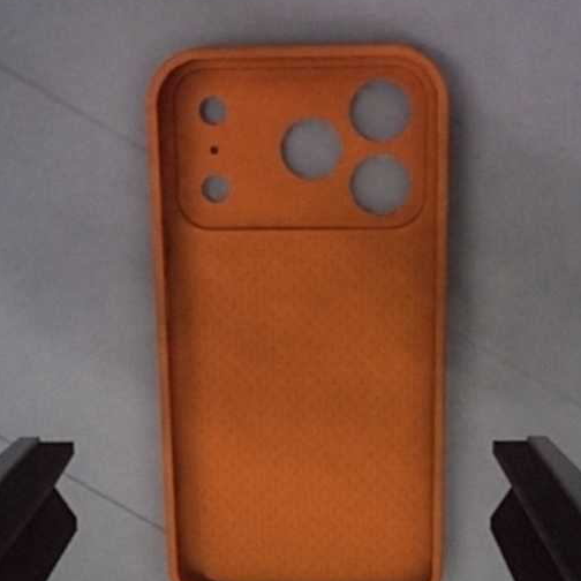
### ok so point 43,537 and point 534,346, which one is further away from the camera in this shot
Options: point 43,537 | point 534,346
point 534,346

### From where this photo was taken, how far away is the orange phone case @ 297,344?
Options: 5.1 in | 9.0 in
9.0 in

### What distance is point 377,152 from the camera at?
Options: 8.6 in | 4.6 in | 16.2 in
8.6 in

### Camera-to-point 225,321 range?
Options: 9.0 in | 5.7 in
9.0 in

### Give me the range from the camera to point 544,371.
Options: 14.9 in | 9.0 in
9.0 in

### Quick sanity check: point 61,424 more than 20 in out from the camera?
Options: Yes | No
No

